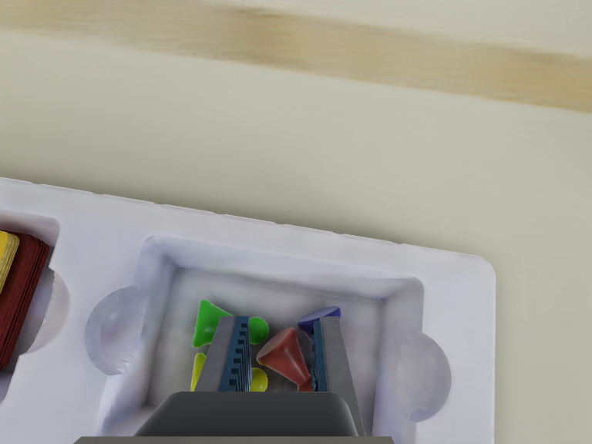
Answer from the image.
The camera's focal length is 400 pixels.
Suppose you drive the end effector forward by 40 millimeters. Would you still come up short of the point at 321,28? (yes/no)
Yes
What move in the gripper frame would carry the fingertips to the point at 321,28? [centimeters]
right: 1.8, up: 10.5, forward: 10.6
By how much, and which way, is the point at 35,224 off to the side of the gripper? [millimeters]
left: 85
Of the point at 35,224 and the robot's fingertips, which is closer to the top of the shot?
The point at 35,224
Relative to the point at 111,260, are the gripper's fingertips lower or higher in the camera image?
Lower
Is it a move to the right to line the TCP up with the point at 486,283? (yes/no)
Yes
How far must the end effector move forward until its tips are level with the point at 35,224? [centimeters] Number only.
2.0
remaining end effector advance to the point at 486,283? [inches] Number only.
0.4
